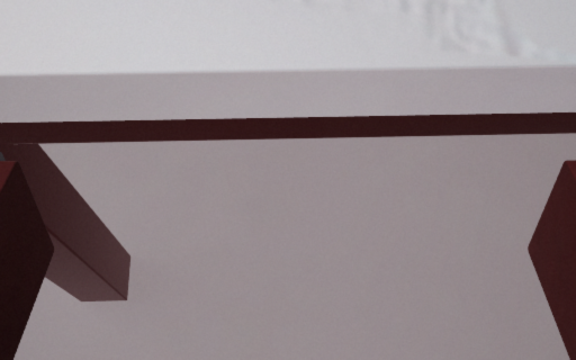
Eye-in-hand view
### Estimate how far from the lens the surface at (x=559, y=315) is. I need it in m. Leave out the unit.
0.10

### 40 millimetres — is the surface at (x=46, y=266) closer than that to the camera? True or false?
False

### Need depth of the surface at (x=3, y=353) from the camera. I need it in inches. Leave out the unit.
4

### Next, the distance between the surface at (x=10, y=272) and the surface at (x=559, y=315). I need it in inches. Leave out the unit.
4

